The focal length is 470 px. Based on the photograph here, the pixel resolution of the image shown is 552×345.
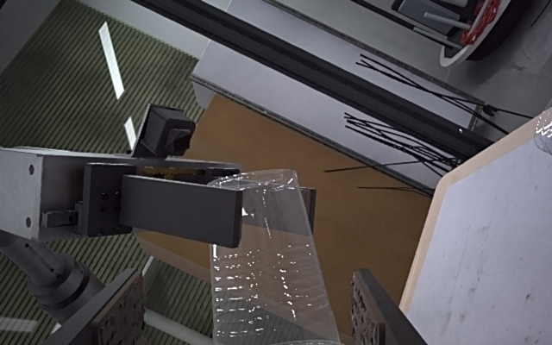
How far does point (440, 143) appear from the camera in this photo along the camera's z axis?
163.6 centimetres

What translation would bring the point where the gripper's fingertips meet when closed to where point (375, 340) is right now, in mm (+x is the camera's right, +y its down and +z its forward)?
(40, -1, -44)

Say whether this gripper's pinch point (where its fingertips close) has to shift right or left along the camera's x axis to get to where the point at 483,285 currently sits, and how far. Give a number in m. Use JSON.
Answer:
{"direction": "right", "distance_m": 0.288}

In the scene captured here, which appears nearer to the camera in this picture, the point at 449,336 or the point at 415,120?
the point at 449,336

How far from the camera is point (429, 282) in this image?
0.791 m

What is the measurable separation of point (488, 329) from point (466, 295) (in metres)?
0.088

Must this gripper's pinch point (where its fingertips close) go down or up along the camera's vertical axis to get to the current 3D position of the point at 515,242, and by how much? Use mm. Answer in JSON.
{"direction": "down", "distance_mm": 41}

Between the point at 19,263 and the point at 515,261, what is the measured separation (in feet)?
1.830

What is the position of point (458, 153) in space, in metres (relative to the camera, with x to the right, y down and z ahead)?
(0.637, -0.068, 1.638)

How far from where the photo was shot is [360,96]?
157.4cm

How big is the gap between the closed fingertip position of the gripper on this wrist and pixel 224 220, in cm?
4.4

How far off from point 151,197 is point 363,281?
0.396 feet

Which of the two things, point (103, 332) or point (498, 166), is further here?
point (498, 166)

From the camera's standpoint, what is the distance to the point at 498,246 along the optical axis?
0.638m

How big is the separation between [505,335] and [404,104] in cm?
114.3

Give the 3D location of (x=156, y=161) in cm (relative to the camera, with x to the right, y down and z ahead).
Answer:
(-7.3, -0.7, 28.5)

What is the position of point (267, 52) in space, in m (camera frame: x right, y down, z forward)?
(-0.027, -0.402, 1.567)

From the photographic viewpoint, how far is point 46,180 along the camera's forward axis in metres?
0.232

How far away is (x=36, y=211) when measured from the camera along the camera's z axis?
23.2cm

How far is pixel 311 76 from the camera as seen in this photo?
5.147 feet

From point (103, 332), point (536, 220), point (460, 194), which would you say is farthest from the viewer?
point (460, 194)

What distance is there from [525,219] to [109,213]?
0.545m

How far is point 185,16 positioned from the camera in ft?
5.132

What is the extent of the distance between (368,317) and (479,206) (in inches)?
26.08

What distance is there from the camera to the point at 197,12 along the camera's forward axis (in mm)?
1594

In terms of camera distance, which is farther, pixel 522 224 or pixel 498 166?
pixel 498 166

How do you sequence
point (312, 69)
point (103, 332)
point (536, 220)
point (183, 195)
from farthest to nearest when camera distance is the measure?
1. point (312, 69)
2. point (536, 220)
3. point (183, 195)
4. point (103, 332)
